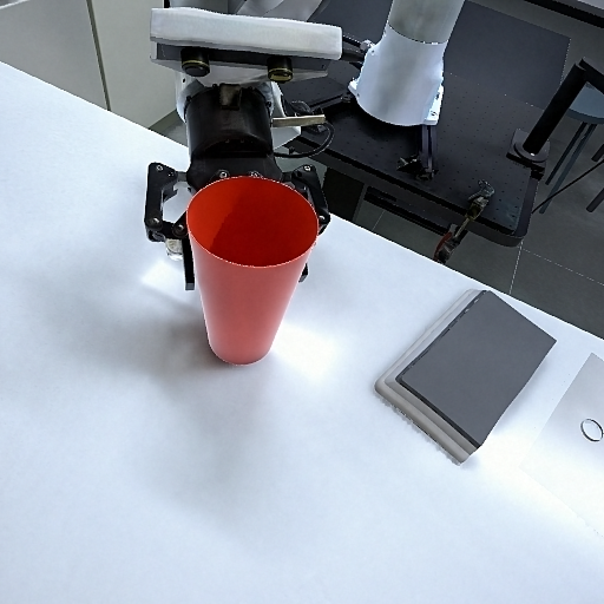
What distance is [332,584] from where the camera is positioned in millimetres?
310

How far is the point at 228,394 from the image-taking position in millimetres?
380

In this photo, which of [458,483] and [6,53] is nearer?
[458,483]

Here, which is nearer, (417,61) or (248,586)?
(248,586)

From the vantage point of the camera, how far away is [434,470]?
1.217ft

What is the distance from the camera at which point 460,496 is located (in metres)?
0.362

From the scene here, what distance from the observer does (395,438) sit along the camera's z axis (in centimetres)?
38.2

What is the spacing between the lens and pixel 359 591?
0.310 m

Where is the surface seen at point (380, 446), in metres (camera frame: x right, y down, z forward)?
(0.066, 0.121, 0.375)

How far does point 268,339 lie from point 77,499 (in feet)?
0.585

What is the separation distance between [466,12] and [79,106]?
1.328 metres

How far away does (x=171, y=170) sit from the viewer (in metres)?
0.358

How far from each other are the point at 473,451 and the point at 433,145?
0.619 meters

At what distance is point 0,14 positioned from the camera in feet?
3.600

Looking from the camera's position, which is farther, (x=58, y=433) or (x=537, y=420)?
(x=537, y=420)

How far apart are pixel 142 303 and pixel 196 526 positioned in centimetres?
20.2

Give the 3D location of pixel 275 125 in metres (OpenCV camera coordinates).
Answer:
(-0.024, -0.161, 0.410)
